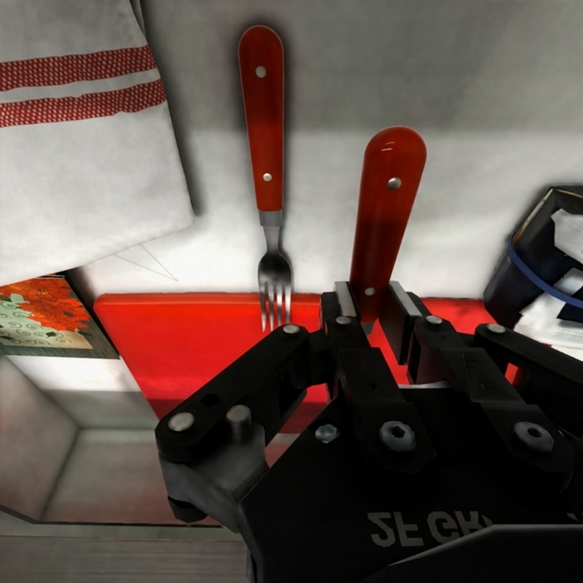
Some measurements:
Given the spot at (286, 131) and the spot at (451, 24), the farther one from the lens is the spot at (286, 131).
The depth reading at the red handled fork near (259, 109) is 173 millimetres.
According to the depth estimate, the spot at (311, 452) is 76 millimetres from the camera.
